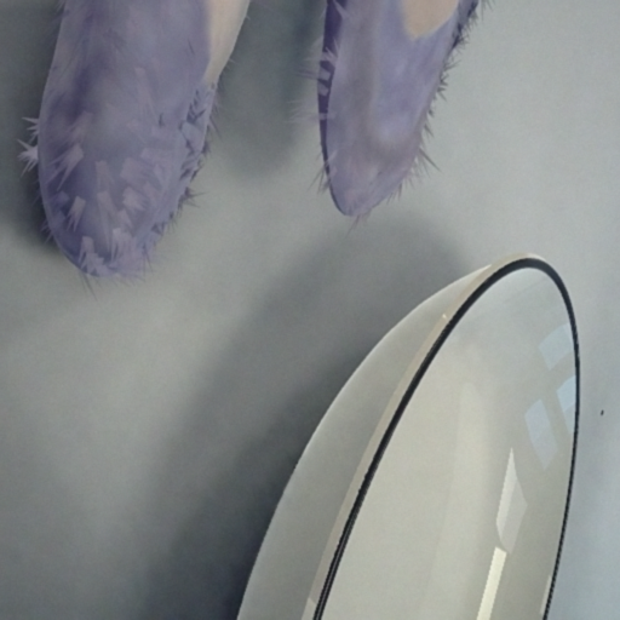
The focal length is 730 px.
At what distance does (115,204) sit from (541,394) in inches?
7.48

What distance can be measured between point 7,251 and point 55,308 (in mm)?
11

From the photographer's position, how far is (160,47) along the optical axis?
0.257 ft

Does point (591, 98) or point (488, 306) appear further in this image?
point (591, 98)

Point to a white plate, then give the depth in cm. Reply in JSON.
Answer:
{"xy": [389, 529], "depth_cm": 18.5}

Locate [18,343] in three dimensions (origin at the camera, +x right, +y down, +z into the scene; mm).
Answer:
(-39, 4, 98)

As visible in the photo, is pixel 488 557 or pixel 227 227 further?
pixel 488 557

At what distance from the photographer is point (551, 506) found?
25.8cm

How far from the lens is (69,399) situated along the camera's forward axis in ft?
0.350

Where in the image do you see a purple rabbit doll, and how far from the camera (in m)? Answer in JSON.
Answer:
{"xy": [103, 107], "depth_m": 0.076}

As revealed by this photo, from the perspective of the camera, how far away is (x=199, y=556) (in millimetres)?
139

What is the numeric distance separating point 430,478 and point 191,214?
0.116m

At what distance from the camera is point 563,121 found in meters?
0.295

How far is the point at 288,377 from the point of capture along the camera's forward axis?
15.5 centimetres

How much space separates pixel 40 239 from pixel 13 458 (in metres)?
0.030

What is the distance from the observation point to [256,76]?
0.427 feet

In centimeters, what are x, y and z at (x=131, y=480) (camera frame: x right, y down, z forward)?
(-2.9, 2.8, 12.0)

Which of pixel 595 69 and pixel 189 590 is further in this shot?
pixel 595 69

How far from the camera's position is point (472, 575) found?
0.817 feet
